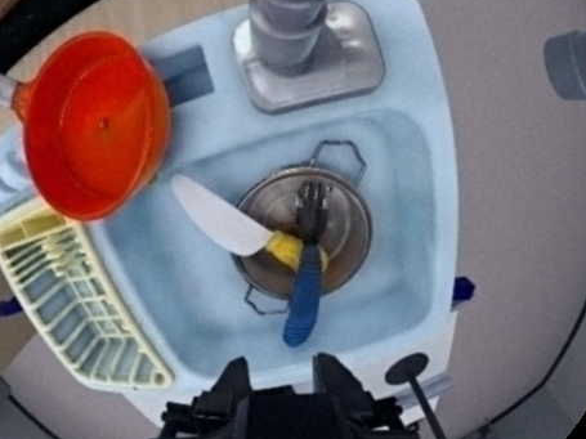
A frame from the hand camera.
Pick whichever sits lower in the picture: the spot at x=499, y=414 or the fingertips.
the spot at x=499, y=414
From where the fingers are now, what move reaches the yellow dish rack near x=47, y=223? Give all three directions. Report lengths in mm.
left by 189 millimeters; up by 71 millimeters; forward by 43 millimeters
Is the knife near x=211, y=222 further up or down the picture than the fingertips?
up
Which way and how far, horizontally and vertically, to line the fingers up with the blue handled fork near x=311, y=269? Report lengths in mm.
right by 23 millimeters; up by 43 millimeters
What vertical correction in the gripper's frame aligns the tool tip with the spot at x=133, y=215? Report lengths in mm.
up by 78 millimeters
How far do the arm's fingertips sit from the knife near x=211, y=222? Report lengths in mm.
approx. 96 millimeters
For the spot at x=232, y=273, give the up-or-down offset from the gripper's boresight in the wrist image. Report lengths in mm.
up by 27 millimeters
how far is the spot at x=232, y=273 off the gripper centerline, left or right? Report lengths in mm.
left by 36 millimeters
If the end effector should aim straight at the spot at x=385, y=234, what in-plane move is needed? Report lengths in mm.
right by 94 millimeters; up by 59 millimeters
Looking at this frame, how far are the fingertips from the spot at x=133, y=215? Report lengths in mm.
approx. 142 millimeters
